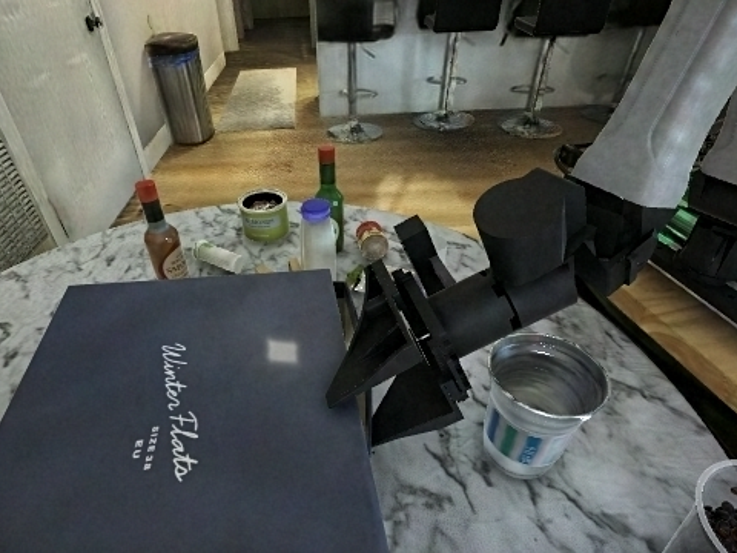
More than 26 cm between the camera and the brown hot sauce bottle seen at (160,255)?
=> Yep.
what is distance of the open green tin can seen at (258,212) to the camera
Measure in centimeters. Tell me briefly.
=> Estimated at 74.3 cm.
Tell me the distance between the camera and the silver cup seen at (536,401). Measure in centimeters. Answer in a sentence.
=> That's 48.5 cm.
Which has the larger depth value, the surface at (85,358) or the surface at (313,438)? Answer in a sentence.
=> The surface at (85,358) sits farther back.
Guess how far the surface at (492,192) is from the lens. Measure in centimeters. Answer in a sentence.
=> It's 33.4 cm away.
Between the silver cup seen at (536,401) and the brown hot sauce bottle seen at (160,255), what's the distance? Measure in centimeters. Tell me briefly.
=> About 50.9 cm.
What distance separates the surface at (43,423) from the camera? Measure in centimeters. Answer in a sentence.
=> That's 31.9 cm.
